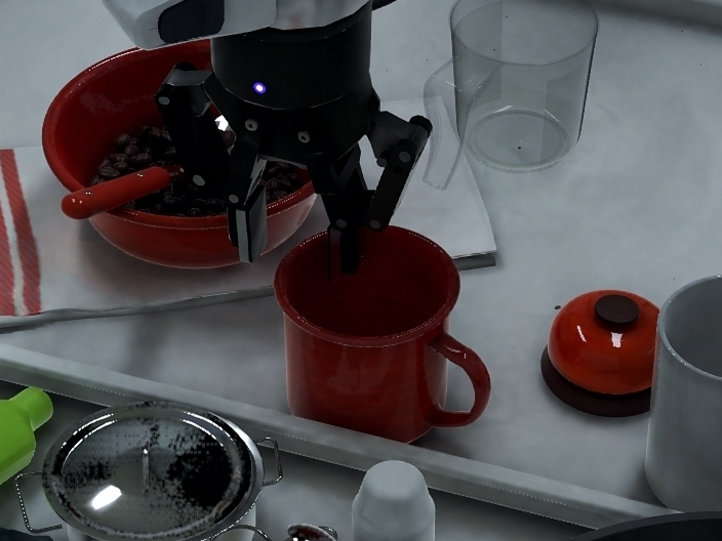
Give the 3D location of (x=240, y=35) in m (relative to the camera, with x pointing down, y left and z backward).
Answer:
(-0.107, 0.055, -1.400)

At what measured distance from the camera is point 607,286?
1627 millimetres

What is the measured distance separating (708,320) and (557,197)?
0.21 meters

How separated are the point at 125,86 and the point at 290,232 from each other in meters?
0.13

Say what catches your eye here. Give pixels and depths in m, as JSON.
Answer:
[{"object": "red handled utensil", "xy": [94, 196], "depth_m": 1.552}, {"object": "clear cup", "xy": [515, 108], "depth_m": 1.661}]

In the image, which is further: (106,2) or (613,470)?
(613,470)

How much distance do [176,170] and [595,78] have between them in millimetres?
281

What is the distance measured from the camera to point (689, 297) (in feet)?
4.87

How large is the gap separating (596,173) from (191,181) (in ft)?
0.95

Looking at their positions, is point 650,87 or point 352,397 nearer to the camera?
point 352,397

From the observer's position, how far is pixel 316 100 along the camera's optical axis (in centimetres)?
141.9

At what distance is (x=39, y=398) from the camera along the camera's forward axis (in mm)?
1537

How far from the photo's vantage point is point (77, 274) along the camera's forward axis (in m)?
1.62

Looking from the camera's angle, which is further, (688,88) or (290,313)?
(688,88)

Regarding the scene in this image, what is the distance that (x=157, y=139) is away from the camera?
5.508 feet

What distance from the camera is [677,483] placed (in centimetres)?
148.2

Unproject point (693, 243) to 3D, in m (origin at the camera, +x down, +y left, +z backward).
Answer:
(-0.015, -0.179, -1.656)

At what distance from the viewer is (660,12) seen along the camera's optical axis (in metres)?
1.81
